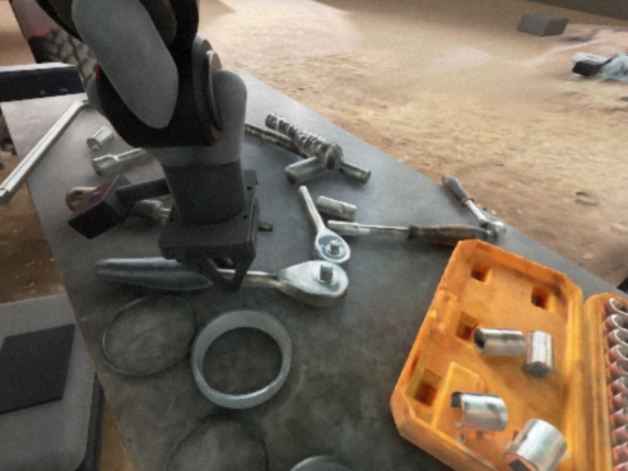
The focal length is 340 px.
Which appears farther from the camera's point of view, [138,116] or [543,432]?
[543,432]

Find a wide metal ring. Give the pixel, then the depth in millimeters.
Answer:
(240,402), 250 millimeters

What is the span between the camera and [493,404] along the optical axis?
0.24 m

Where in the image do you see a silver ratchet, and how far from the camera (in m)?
(315, 281), 0.339 m

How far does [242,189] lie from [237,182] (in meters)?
0.01

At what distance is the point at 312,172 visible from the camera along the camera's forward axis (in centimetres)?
49.4

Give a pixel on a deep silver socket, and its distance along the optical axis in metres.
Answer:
(348, 214), 0.439 metres

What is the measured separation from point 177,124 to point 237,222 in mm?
98

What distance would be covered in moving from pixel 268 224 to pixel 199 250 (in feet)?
0.57

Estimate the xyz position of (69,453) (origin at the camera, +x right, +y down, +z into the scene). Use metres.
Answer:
(-0.494, 0.441, 0.661)

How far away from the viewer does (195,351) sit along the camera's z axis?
271 mm

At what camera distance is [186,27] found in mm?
149

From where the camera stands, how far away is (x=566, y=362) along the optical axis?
0.993ft

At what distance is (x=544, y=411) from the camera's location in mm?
271

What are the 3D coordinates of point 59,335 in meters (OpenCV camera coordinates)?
(-0.635, 0.249, 0.823)

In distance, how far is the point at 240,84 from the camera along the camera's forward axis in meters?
0.19

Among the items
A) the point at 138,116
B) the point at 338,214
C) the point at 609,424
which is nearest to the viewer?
the point at 138,116

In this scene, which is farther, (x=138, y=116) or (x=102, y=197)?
(x=102, y=197)

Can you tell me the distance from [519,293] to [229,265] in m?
0.31

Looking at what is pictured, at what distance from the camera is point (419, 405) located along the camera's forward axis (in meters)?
0.26
